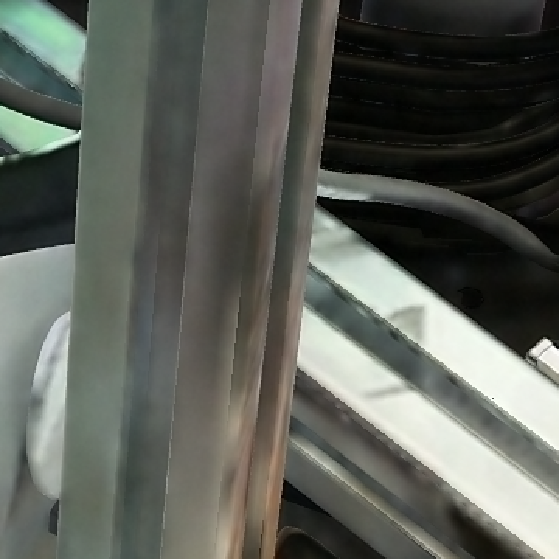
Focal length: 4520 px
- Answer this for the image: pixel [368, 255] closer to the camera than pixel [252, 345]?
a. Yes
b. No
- b
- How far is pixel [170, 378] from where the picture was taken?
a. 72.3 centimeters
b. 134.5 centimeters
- a
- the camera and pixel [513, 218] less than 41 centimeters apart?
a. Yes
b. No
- b
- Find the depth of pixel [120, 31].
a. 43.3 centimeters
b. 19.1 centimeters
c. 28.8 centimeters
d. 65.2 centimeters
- d
